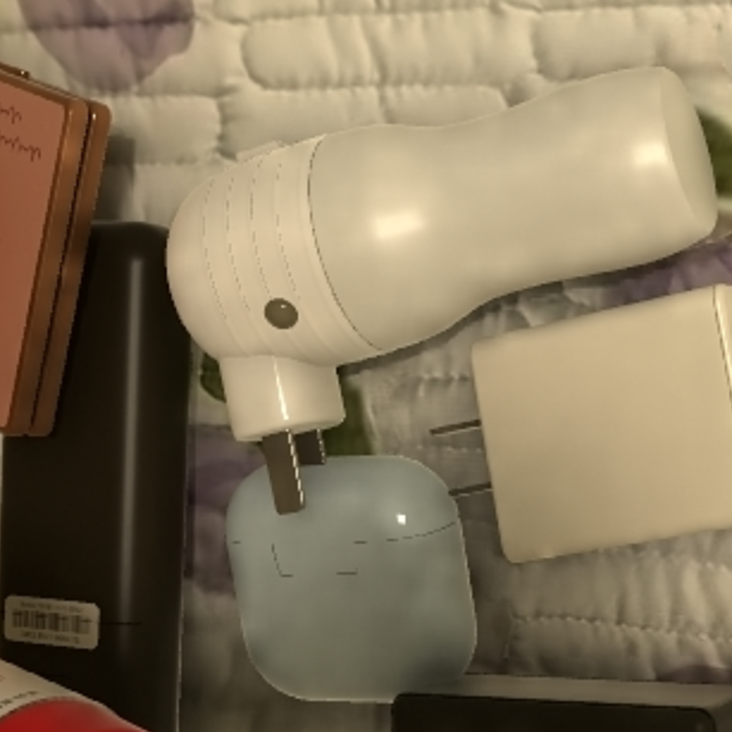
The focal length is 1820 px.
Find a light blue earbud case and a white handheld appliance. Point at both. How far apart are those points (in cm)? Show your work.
Light blue earbud case: at (377, 604), depth ≈ 35.9 cm
White handheld appliance: at (256, 289), depth ≈ 34.2 cm
Offset in the image plane ≈ 6.5 cm
Depth offset = 35.9 - 34.2 = 1.7 cm
Total distance = √(offset in the image plane² + depth offset²) = √(6.5² + 1.7²) = 6.7 cm
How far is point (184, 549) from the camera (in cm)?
39.9
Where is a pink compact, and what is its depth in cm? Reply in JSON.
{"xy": [22, 208], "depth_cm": 36.7}
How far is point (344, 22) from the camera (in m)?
0.374
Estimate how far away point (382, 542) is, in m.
0.356
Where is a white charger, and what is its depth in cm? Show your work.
Pixel: (597, 396)
Edge pixels: (586, 315), (628, 543)
Apparent span = √((628 - 586)² + (543 - 315)²) = 232 px
Actual span ≈ 4.3 cm
Distance from the camera = focal length × actual span / apparent span = 1820 × 4.3 / 232 = 33.7 cm
